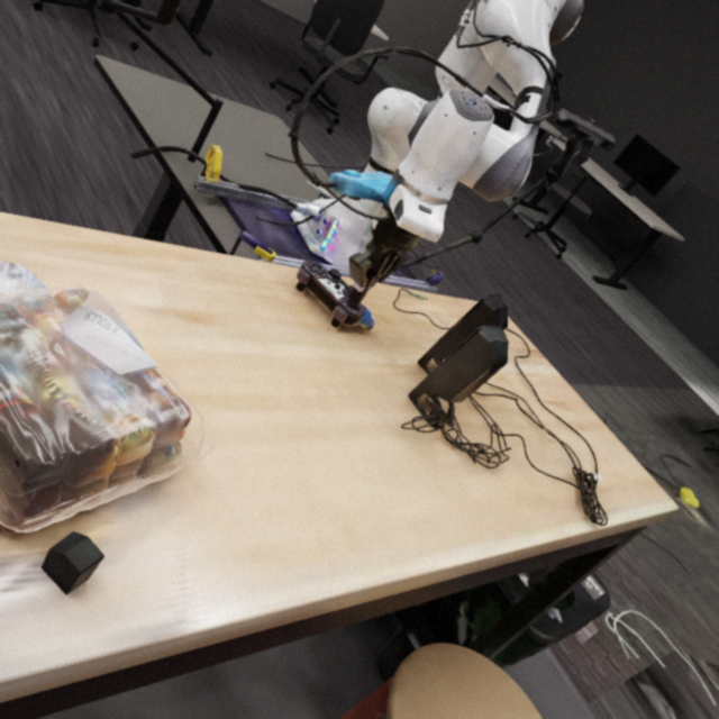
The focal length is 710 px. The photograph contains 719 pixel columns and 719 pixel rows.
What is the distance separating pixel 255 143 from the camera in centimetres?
193.7

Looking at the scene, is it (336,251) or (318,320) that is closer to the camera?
(318,320)

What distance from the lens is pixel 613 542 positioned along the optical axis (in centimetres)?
133.2

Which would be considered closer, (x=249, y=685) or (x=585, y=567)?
(x=585, y=567)

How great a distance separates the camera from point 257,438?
0.833 metres

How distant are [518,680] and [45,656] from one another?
2005mm

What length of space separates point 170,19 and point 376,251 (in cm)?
53.0

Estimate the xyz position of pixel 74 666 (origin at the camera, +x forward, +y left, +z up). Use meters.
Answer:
(0.530, 0.213, -0.230)

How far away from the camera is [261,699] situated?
1.688 m

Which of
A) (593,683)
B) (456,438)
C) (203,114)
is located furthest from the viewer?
(593,683)

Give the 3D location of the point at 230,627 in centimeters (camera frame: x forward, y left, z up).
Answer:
(63.2, 11.5, -23.9)

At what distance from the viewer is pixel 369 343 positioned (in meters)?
1.170

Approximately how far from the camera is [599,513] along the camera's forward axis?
1.118 meters

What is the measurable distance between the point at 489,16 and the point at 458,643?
1387 millimetres

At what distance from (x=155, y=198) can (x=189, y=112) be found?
0.335 metres

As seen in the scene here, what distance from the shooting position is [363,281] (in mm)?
1076

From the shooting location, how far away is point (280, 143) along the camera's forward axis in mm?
2049
